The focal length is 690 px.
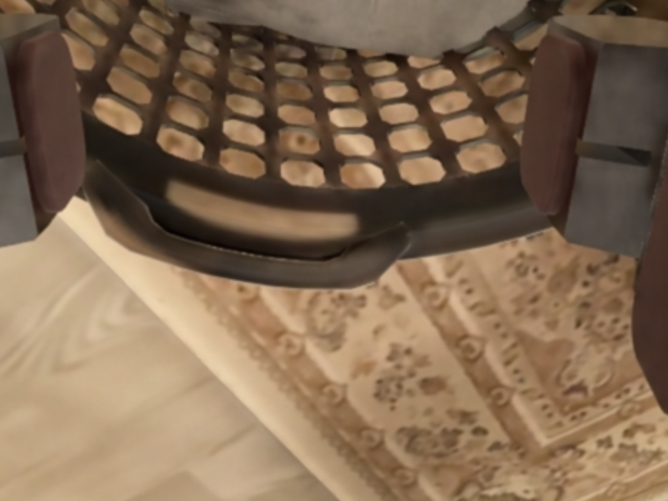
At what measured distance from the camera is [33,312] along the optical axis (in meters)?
0.673

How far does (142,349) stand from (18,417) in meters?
0.171

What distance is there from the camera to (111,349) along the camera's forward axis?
709 millimetres

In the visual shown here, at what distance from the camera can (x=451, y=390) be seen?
793 millimetres

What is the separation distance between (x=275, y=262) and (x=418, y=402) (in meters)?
0.548

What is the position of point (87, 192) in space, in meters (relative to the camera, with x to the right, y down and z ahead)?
(-0.097, -0.023, 0.272)

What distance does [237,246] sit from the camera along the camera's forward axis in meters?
0.295

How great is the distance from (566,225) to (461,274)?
0.593m

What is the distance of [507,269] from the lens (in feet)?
2.336

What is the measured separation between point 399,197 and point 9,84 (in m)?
0.227

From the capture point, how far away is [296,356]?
73.7 centimetres

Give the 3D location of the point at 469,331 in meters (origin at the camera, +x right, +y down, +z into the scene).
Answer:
(0.145, 0.089, 0.750)

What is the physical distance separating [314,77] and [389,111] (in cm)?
21.0

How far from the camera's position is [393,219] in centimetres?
31.0

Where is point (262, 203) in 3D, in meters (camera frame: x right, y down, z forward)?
(-0.031, -0.020, 0.303)

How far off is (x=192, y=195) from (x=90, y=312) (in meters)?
0.442

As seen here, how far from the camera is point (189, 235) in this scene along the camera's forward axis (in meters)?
0.290

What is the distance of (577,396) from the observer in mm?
825
